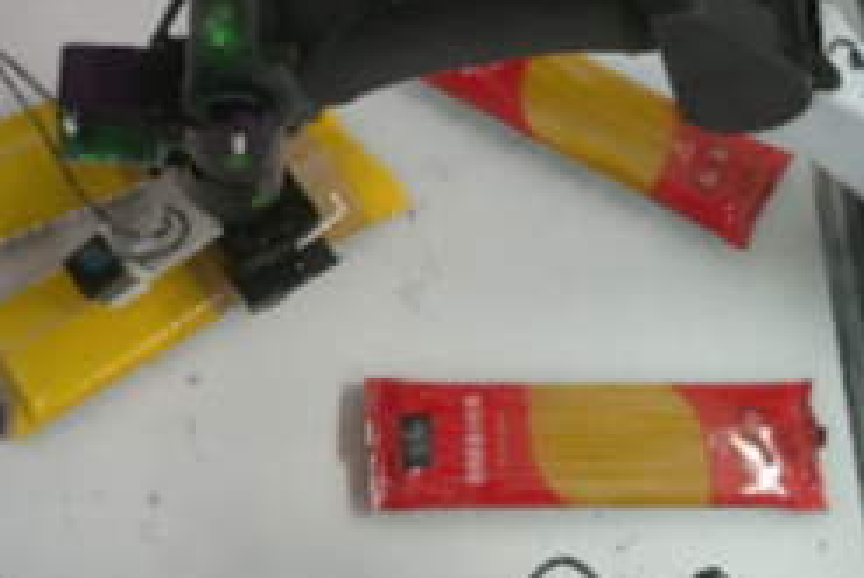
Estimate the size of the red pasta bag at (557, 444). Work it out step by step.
True size ~ 29.9 cm
Edge pixels: (363, 444), (824, 444)
Size in the image = 824 - 363 = 461 px
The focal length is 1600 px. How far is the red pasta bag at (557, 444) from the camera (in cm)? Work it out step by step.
Depth = focal length * true size / size in the image = 1600 * 29.9 / 461 = 103.8 cm
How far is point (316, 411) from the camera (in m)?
1.04
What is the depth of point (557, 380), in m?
1.06
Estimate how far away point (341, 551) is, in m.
1.01
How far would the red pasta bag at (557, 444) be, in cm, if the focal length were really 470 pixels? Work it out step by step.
Depth = focal length * true size / size in the image = 470 * 29.9 / 461 = 30.5 cm
